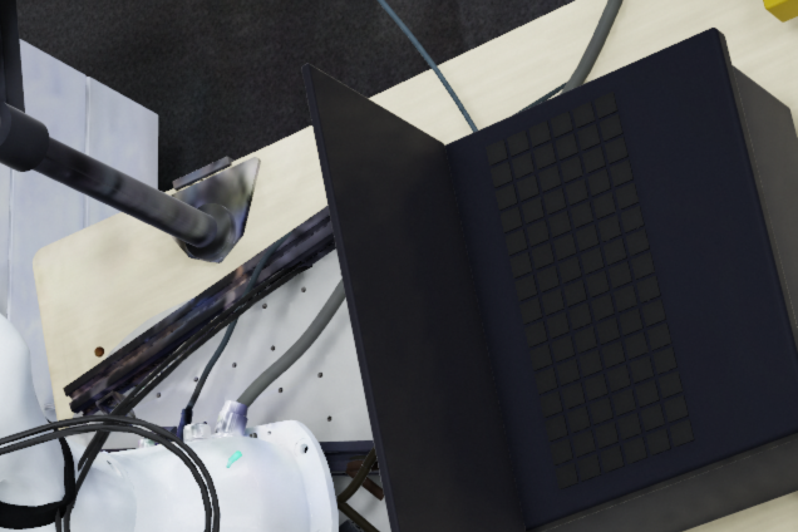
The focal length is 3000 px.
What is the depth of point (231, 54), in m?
3.778
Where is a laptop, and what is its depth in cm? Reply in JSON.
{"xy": [542, 294], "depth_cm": 223.3}
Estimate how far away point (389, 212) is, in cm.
217.9
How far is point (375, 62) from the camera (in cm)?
365.8
